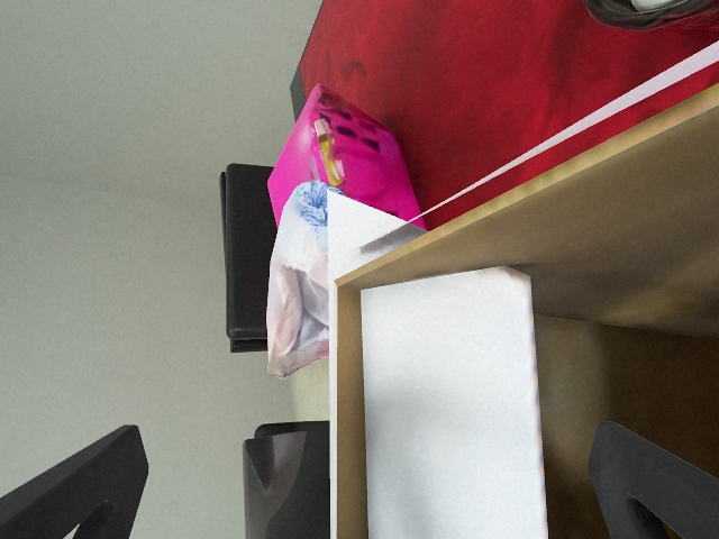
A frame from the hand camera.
Using depth, how far is pixel (604, 9) from pixel (592, 504) (mm)?

I'd say 258 mm.

Need depth of pixel (364, 30) from the camera. Answer in mm.

I'd estimate 742 mm.

How far does pixel (592, 504) lie from the point of view of this shot (mm)?

It's about 162 mm away.

Ranking pixel (604, 9) and pixel (445, 370) by distance from the camera, which comes out farther?

Pixel (604, 9) lies farther out.

Quick one: pixel (646, 101) nearer the lens than pixel (574, 216)? Write 1 for yes and 0 for no.

0

